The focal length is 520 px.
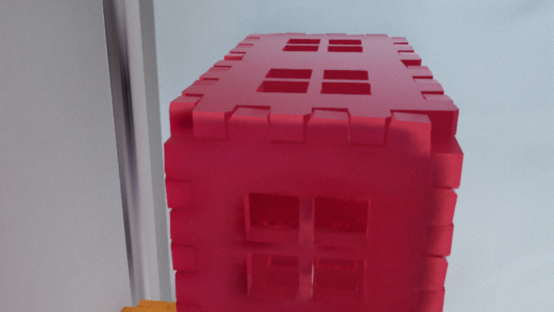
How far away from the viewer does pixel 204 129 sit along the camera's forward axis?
0.303 feet

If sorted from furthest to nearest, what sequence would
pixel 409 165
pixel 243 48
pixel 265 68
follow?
pixel 243 48 > pixel 265 68 > pixel 409 165

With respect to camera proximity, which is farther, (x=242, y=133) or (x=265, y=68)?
(x=265, y=68)

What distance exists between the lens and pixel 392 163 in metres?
0.090

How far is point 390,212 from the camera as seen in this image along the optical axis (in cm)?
9.3

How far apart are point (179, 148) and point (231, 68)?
0.037 metres

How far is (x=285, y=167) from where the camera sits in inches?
3.65

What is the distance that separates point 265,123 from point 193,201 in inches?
0.83

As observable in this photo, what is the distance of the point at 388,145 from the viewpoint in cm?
8.9

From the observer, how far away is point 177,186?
0.097m

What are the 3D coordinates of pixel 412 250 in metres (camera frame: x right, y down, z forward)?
(0.025, 0.017, 0.096)

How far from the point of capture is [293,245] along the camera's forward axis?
0.322ft

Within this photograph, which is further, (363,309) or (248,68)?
(248,68)

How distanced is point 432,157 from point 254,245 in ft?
0.121

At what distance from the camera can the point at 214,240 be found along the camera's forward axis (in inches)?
3.93

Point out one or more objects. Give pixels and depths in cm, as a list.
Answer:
- red toy block (371,142): 9.0 cm

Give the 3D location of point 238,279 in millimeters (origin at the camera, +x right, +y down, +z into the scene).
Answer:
(-8, 24, 103)

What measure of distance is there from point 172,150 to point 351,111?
3.3 centimetres
